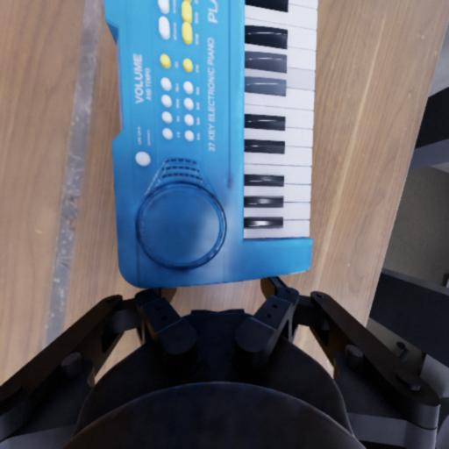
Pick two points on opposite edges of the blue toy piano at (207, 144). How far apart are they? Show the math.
Actual span ≈ 16.0 cm
Edge pixels: (111, 144), (311, 144)
Apparent span = 311 − 111 = 200 px
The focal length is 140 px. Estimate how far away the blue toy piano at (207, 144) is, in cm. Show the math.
Distance from the camera = focal length × actual span ÷ apparent span = 140 × 16.0 ÷ 200 = 11.2 cm
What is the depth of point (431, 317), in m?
0.313
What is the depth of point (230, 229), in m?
0.112
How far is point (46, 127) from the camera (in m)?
0.162
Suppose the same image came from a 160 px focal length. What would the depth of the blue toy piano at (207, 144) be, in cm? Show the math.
Distance from the camera = focal length × actual span ÷ apparent span = 160 × 16.0 ÷ 200 = 12.8 cm
